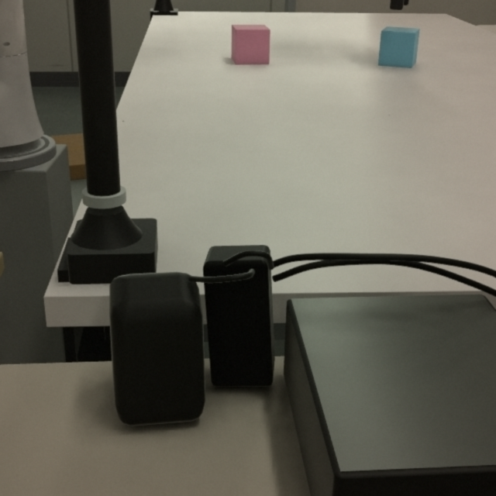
Please check if the small desk gadget at (166, 328)'s width goes beyond 0.084m. No
i need the depth for the blue cube at (404, 44) 1.31m
how far apart the pink cube at (245, 38) and the small desk gadget at (166, 328) 0.96m
How broad is the blue cube at (404, 44)? 0.07m
Depth reading at the pink cube at (245, 38)? 1.31m
How wide do my fingers need to spread to hold the pink cube at (245, 38)? 0.07m
Measure longest side of the small desk gadget at (166, 328). 0.09m
